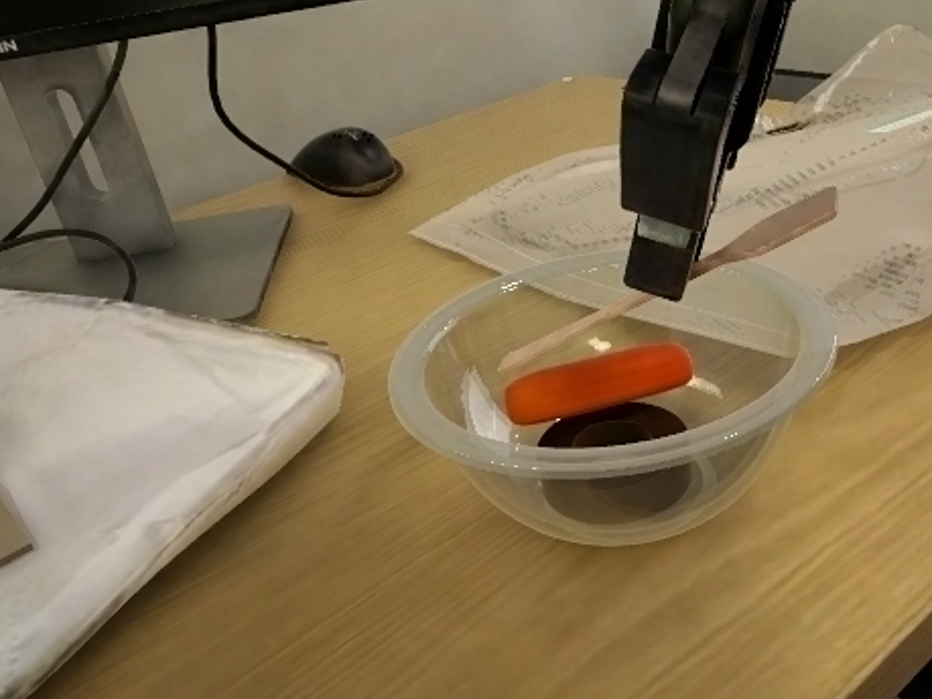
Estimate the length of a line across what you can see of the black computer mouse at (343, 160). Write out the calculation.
Actual span ≈ 4.9 cm
Opposite edges: (343, 128), (343, 186)
Span in pixels = 186 − 128 = 58 px
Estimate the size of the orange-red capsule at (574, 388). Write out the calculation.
Actual span ≈ 8.6 cm
Opposite edges: (503, 406), (690, 359)
Span in pixels = √((690 − 503)² + (406 − 359)²) = 193 px
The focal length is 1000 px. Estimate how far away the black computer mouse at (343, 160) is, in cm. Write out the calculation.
Depth = focal length × actual span ÷ span in pixels = 1000 × 4.9 ÷ 58 = 84.5 cm
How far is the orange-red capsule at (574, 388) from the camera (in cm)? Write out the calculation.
Depth = focal length × actual span ÷ span in pixels = 1000 × 8.6 ÷ 193 = 44.6 cm
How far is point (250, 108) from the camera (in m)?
0.940
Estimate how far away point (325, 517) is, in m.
0.446
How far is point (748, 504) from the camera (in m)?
0.417
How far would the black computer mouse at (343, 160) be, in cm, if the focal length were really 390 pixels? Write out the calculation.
Depth = focal length × actual span ÷ span in pixels = 390 × 4.9 ÷ 58 = 32.9 cm
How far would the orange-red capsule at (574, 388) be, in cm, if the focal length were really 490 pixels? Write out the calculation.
Depth = focal length × actual span ÷ span in pixels = 490 × 8.6 ÷ 193 = 21.8 cm
